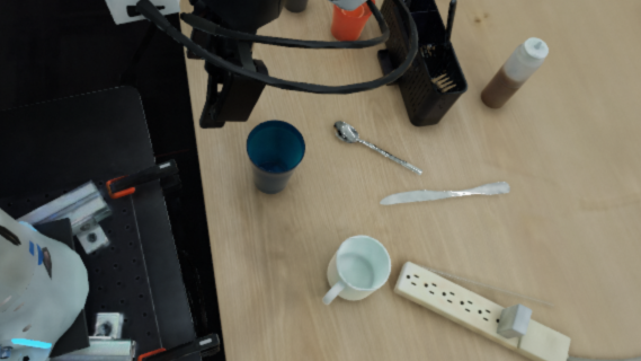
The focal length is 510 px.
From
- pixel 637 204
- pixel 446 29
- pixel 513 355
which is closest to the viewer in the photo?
pixel 513 355

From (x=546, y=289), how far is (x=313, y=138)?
445 mm

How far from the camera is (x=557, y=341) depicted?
78.4cm

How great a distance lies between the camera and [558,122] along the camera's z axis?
0.977 meters

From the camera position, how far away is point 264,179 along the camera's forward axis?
2.515 feet

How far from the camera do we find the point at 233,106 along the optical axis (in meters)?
0.377

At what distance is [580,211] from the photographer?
0.910 m

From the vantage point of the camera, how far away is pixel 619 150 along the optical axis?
3.188 ft

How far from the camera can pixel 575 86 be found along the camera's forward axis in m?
1.016

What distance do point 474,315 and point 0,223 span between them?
0.639 metres

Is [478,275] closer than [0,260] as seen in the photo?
No

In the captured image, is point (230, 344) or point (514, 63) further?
point (514, 63)

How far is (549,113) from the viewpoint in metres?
0.982

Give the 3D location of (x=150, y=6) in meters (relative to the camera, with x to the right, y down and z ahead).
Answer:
(-0.088, -0.090, 0.258)

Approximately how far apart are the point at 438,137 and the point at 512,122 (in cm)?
14.6

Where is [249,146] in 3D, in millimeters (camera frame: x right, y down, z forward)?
(-106, -51, 753)

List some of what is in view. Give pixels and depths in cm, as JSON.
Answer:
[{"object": "blue cup", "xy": [275, 155], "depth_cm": 83.5}, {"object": "silver knife", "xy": [482, 190], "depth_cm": 89.4}, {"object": "gray plug adapter", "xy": [516, 320], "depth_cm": 74.3}, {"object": "white power strip", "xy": [480, 319], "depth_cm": 78.4}, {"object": "white mug", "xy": [358, 267], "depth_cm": 80.5}, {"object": "silver spoon", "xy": [343, 129], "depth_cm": 89.9}]

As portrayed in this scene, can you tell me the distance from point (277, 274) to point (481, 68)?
1.836ft
